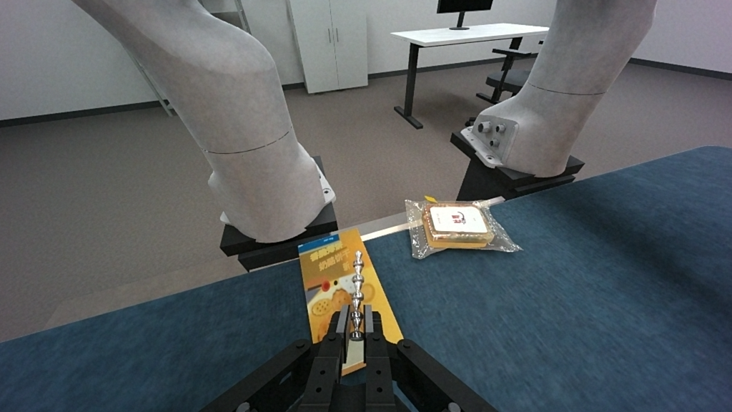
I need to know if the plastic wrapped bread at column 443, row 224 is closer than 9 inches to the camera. No.
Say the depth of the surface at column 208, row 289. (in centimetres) 28.6 centimetres.
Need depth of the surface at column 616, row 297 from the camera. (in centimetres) 26.1 centimetres.
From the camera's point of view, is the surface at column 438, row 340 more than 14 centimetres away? Yes.
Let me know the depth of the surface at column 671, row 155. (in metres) 0.471 metres.
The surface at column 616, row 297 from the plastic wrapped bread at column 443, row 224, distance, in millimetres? 217 millimetres.
